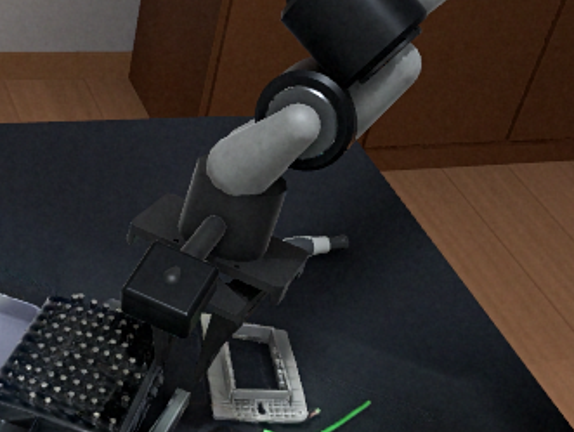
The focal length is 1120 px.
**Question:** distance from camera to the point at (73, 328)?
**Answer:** 0.75 m

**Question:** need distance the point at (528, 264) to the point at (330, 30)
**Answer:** 1.91 m

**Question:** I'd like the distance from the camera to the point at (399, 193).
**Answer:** 2.54 m

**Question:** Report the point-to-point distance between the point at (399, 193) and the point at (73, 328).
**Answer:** 1.85 m

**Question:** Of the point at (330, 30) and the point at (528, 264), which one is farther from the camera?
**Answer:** The point at (528, 264)

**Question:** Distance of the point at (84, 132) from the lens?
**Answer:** 1.02 m

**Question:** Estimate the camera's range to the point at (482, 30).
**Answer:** 2.43 m

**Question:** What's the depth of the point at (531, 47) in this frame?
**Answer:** 2.52 m

